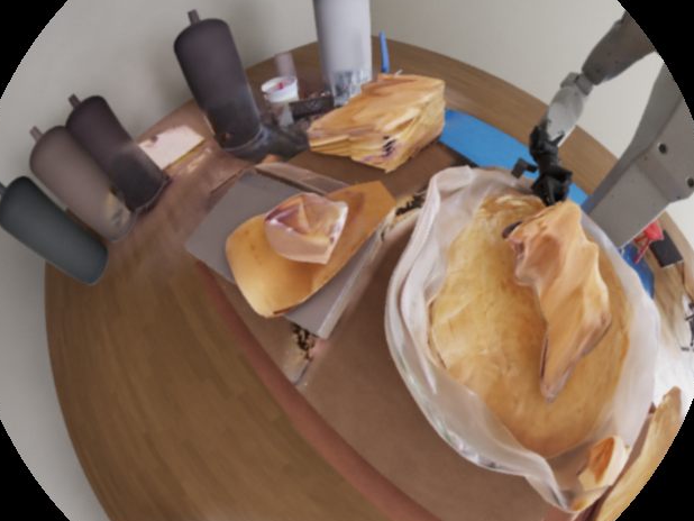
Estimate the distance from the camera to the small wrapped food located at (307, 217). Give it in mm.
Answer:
approximately 416 millimeters
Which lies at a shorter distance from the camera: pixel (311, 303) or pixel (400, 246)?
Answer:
pixel (311, 303)
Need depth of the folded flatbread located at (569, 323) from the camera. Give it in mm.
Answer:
approximately 350 millimeters
